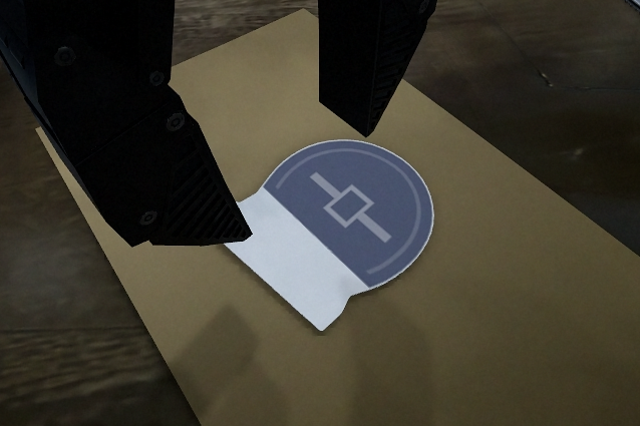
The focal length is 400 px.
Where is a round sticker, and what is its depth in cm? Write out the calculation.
Position in the image: (361, 240)
Edges: (281, 163), (385, 282)
Span in pixels = √((385 − 281)² + (282 − 163)²) = 158 px
Real span ≈ 10.0 cm
Distance from the camera = focal length × real span ÷ span in pixels = 400 × 10.0 ÷ 158 = 25.3 cm
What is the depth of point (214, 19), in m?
0.376
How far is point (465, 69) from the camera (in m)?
0.340
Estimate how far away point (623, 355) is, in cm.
20.8
